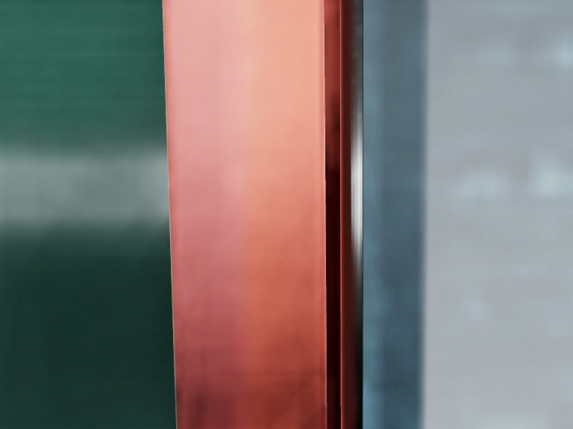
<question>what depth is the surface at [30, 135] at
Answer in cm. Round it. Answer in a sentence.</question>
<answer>The surface at [30, 135] sits 14 centimeters from the camera.</answer>
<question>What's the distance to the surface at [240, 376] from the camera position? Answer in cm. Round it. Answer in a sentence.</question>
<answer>The z-distance from the camera to the surface at [240, 376] is 8 centimeters.</answer>
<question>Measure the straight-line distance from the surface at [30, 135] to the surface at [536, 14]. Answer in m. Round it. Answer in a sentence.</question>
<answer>The surface at [30, 135] and the surface at [536, 14] are 0.11 meters apart.</answer>
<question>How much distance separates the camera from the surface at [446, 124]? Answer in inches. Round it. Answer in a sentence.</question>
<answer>The depth of the surface at [446, 124] is 3 inches.</answer>
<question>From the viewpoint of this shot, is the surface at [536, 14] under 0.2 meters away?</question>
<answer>yes</answer>
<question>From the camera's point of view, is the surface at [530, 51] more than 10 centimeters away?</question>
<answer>no</answer>
